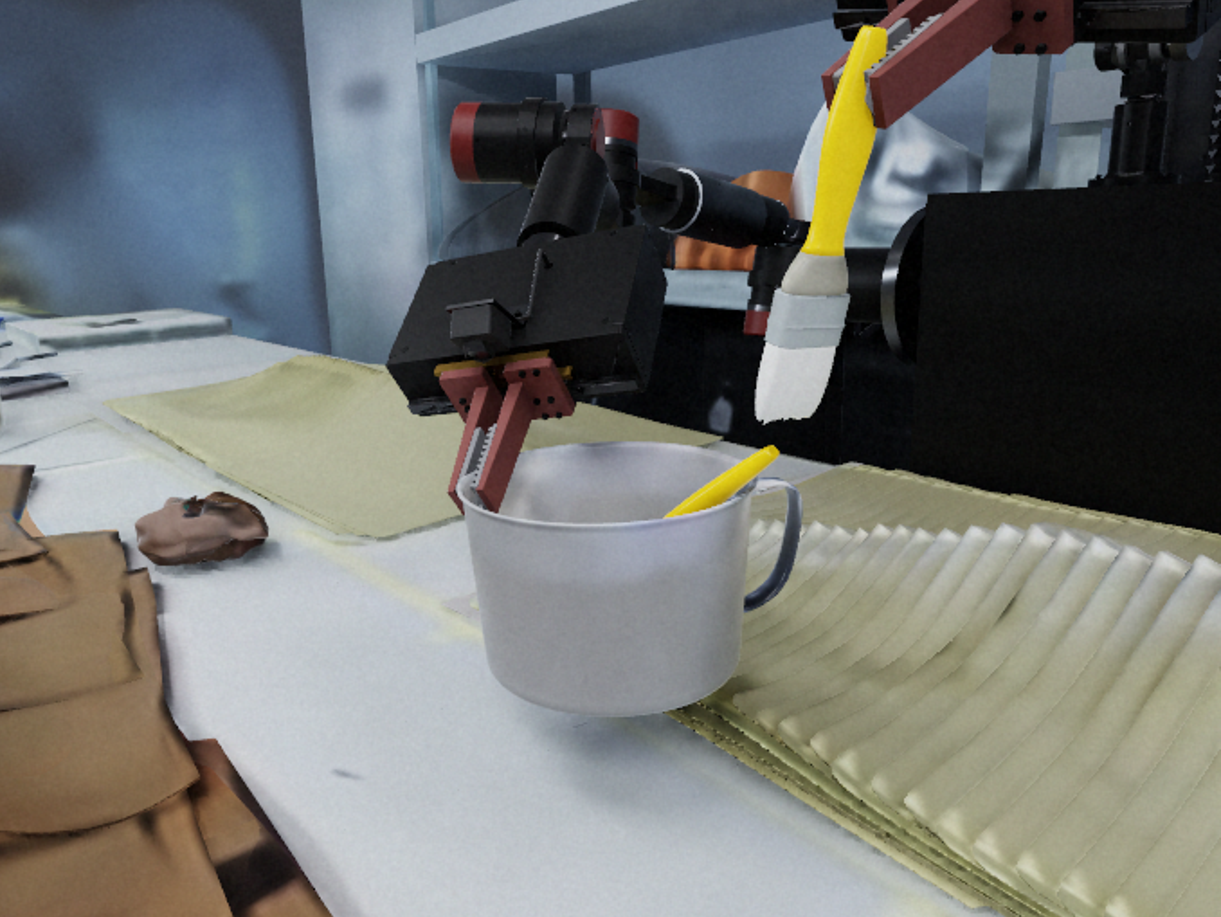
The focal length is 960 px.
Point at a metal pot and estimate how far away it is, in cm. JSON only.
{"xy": [642, 597], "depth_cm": 39.5}
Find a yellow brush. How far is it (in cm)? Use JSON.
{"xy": [847, 136], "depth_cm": 32.8}
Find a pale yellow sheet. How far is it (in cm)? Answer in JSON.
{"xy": [195, 427], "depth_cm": 123.6}
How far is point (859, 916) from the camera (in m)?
0.371
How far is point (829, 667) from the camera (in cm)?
54.5
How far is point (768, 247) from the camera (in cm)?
111.6
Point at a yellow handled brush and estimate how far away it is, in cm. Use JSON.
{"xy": [764, 458], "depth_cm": 39.6}
